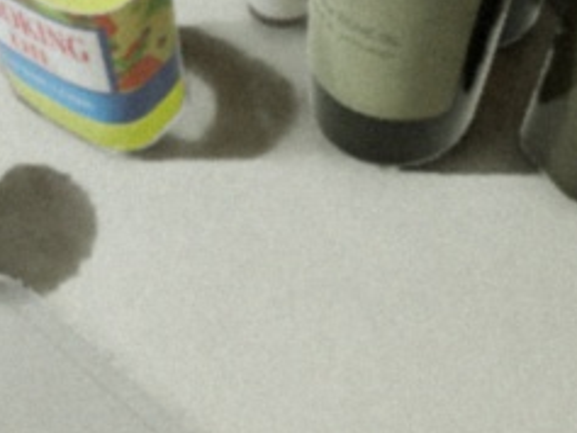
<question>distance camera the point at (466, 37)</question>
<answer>Approximately 0.439 m.</answer>
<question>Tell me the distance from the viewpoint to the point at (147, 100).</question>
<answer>Approximately 0.496 m.</answer>
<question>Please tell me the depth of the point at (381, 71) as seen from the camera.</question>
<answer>Approximately 0.455 m.</answer>
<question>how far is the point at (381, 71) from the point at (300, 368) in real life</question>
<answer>Approximately 0.148 m.</answer>
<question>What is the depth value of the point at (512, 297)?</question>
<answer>Approximately 0.483 m.</answer>
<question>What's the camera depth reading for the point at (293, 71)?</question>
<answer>Approximately 0.562 m.</answer>
